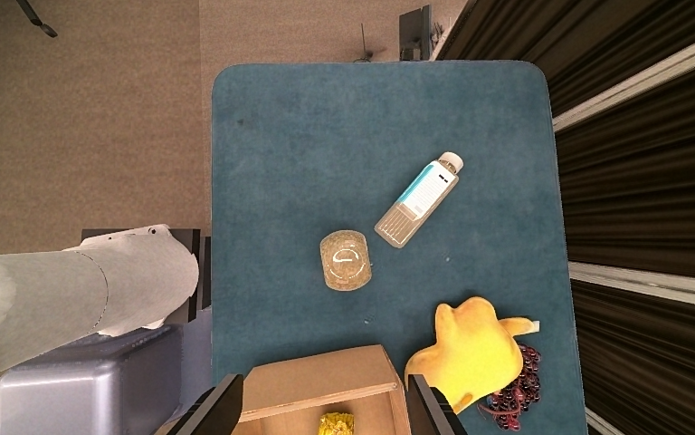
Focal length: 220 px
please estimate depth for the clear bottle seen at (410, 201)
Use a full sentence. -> Seen from the camera, the clear bottle seen at (410, 201) lies at a depth of 37.7 centimetres.
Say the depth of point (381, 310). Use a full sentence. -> The camera's distance to point (381, 310) comes out to 41.6 centimetres.
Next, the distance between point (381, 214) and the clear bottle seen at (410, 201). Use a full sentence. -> The clear bottle seen at (410, 201) lies at a distance from point (381, 214) of about 7.1 centimetres.
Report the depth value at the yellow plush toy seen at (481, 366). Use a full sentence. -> Looking through the camera, the yellow plush toy seen at (481, 366) is about 32.3 centimetres away.
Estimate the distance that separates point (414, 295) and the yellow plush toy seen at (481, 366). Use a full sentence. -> Between point (414, 295) and the yellow plush toy seen at (481, 366), the distance is 13.9 centimetres.
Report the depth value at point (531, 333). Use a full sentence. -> The camera is separated from point (531, 333) by 41.7 centimetres.
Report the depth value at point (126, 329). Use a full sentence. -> Measured from the camera, point (126, 329) is 31.9 centimetres away.
